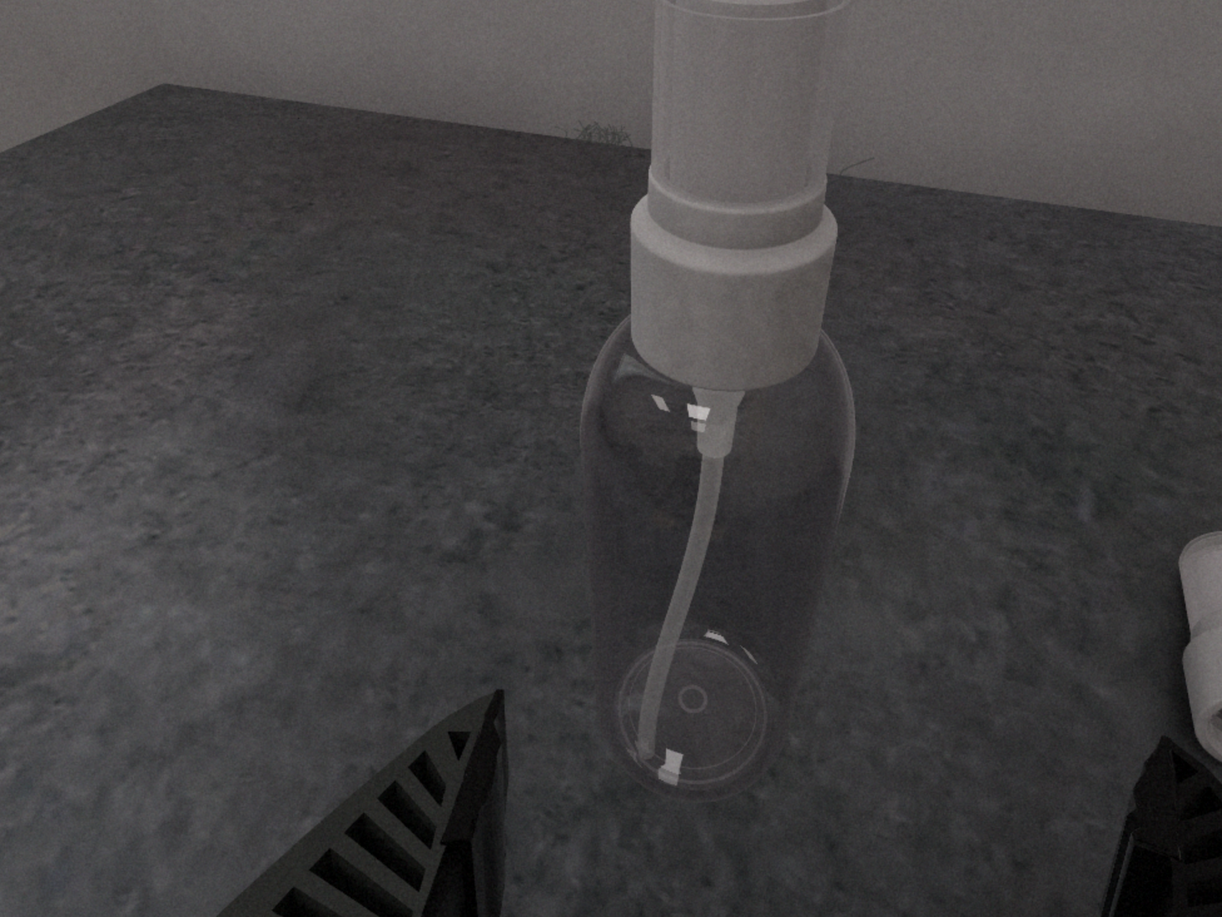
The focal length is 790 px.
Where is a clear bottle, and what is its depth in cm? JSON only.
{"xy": [688, 669], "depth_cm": 11.3}
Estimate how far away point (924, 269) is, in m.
0.288
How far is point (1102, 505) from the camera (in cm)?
19.9
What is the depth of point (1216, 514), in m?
0.197
